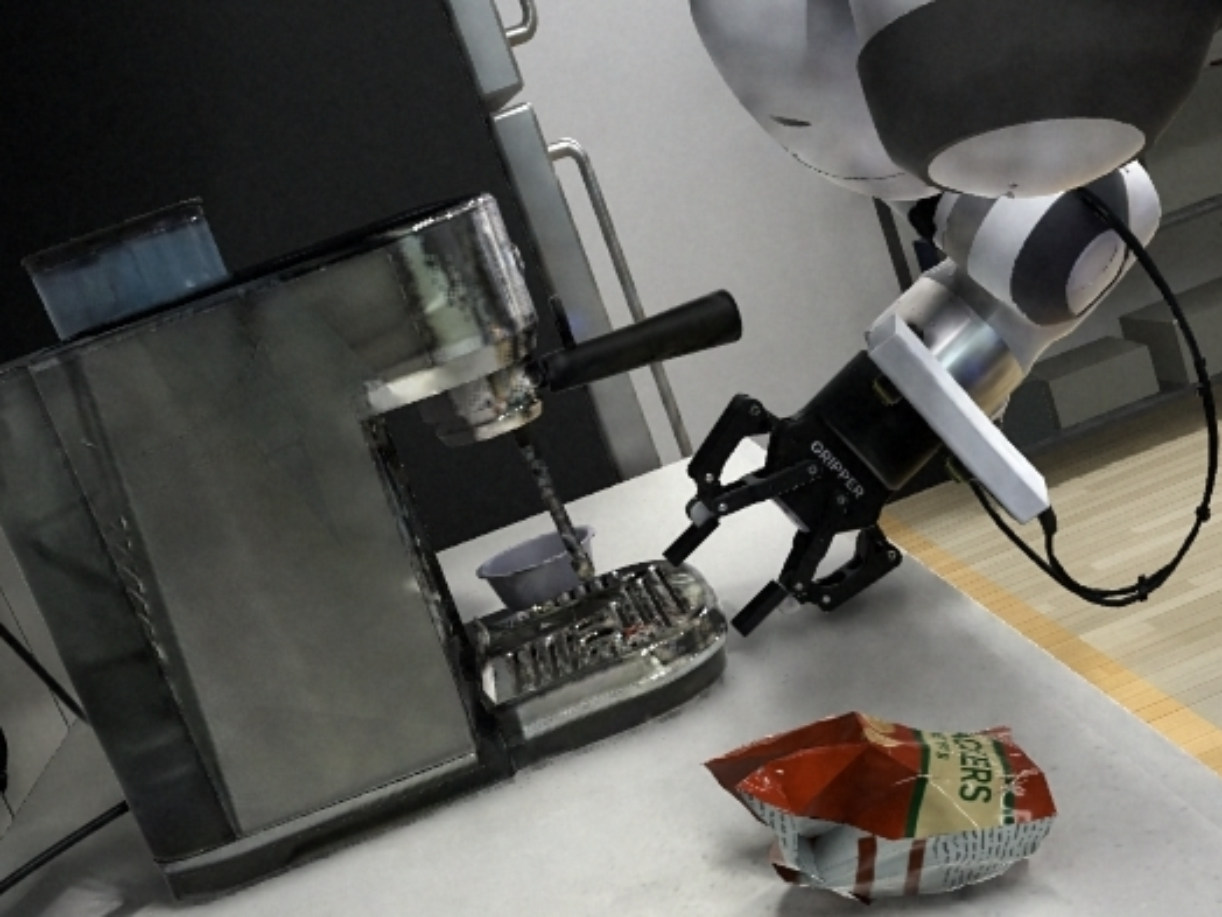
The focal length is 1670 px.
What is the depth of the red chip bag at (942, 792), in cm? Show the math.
True span ≈ 10.3 cm
Edge pixels: (772, 827), (1044, 772)
Span in pixels = √((1044 - 772)² + (827 - 772)²) = 278 px
Depth = focal length · true span / span in pixels = 1670 · 10.3 / 278 = 61.9 cm
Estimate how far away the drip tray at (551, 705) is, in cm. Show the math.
True span ≈ 14.6 cm
Edge pixels: (481, 699), (725, 612)
Span in pixels = √((725 - 481)² + (699 - 612)²) = 259 px
Depth = focal length · true span / span in pixels = 1670 · 14.6 / 259 = 94.1 cm
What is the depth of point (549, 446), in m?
1.597
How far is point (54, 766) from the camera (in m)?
1.282
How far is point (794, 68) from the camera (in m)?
0.592
